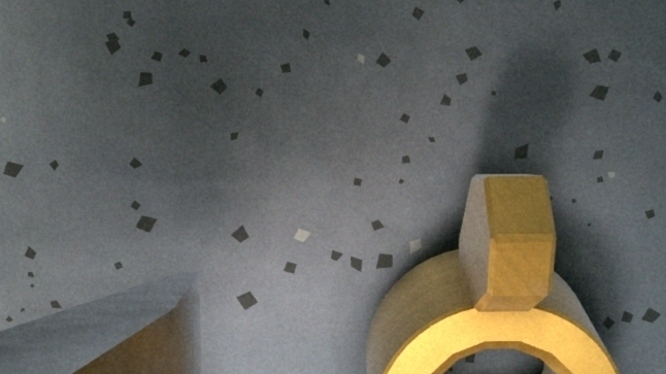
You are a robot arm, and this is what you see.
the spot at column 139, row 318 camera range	7.3 cm
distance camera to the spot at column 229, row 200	12.0 cm
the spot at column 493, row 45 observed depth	11.6 cm
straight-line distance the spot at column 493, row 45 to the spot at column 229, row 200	2.9 cm
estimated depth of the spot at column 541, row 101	11.7 cm
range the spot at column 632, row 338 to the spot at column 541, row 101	2.6 cm
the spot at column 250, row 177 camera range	11.9 cm
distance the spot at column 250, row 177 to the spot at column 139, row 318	4.7 cm
